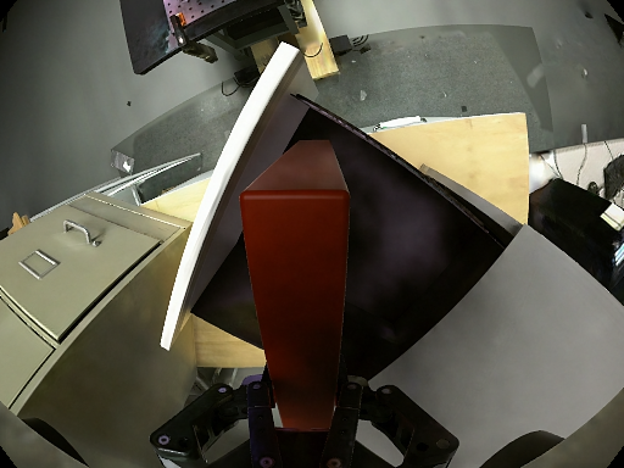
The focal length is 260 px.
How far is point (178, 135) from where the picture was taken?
4.444 feet

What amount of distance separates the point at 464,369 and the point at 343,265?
0.17m

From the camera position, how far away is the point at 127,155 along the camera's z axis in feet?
4.65

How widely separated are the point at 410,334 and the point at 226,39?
128.8 centimetres

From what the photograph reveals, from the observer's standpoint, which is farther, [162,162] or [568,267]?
[162,162]

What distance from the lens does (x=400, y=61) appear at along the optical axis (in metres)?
1.11

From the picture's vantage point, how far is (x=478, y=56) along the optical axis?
3.346 feet

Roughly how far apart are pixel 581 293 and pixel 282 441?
0.658 ft

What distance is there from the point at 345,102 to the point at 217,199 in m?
1.25

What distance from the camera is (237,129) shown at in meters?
0.18

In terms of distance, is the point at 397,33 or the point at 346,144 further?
the point at 397,33

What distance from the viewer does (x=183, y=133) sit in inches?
53.05

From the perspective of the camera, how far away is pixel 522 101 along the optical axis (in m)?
1.08

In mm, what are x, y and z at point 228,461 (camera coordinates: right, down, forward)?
(-34, 93, 73)

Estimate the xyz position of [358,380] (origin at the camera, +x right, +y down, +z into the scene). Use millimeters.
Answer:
(29, 90, 139)

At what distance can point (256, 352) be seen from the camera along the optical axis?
781 mm

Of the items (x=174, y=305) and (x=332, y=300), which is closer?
(x=332, y=300)
